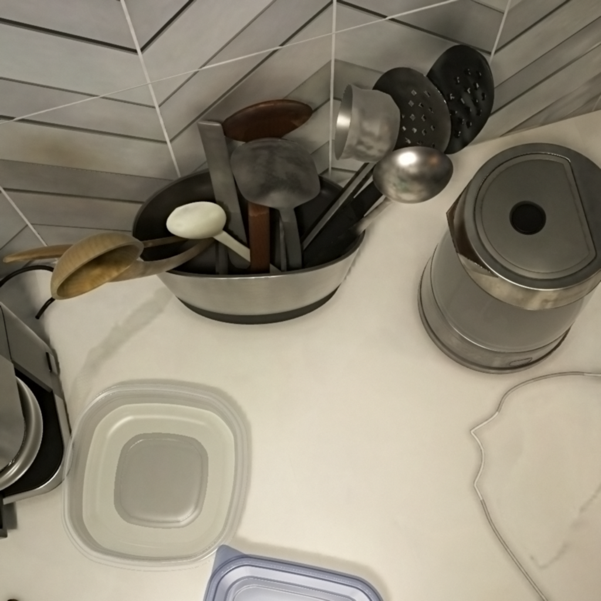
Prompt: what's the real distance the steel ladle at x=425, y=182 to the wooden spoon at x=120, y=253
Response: 25.0 centimeters

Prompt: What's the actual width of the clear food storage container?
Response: 17.2 centimeters

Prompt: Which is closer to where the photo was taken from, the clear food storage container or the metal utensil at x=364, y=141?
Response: the metal utensil

